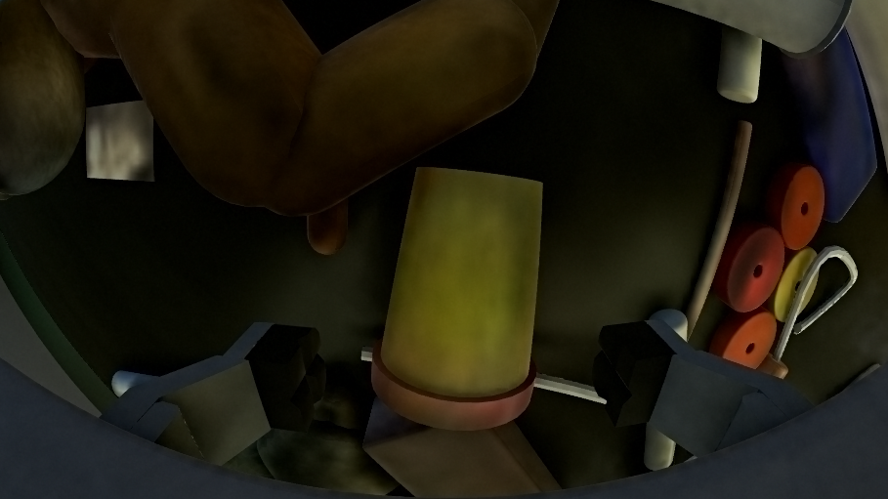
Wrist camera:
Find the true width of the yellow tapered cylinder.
around 3.5 cm
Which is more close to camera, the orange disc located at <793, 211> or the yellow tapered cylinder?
the yellow tapered cylinder
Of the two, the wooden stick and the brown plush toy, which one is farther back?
the wooden stick
